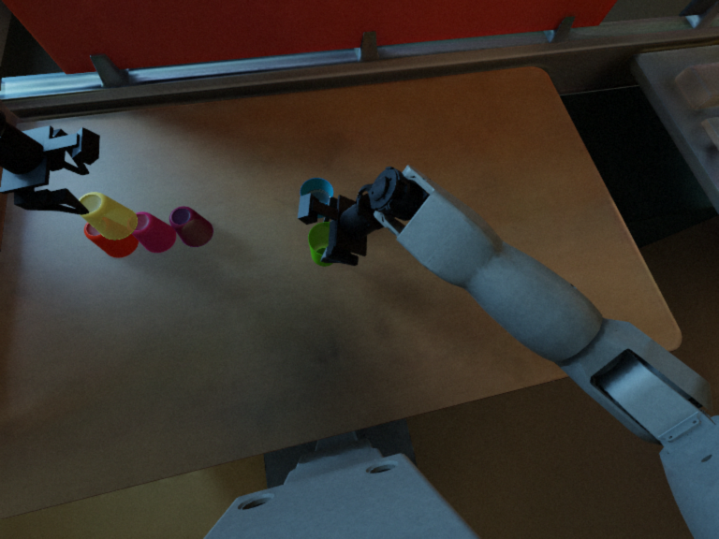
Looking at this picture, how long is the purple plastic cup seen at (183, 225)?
It's 10.2 centimetres long.
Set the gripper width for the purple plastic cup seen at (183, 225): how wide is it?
I'd estimate 6.7 centimetres.
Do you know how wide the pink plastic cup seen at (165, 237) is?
8.7 centimetres, roughly.
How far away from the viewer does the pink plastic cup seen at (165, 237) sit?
I'd say 73.2 centimetres.
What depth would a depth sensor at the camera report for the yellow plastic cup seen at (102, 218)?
Looks like 61.0 centimetres.
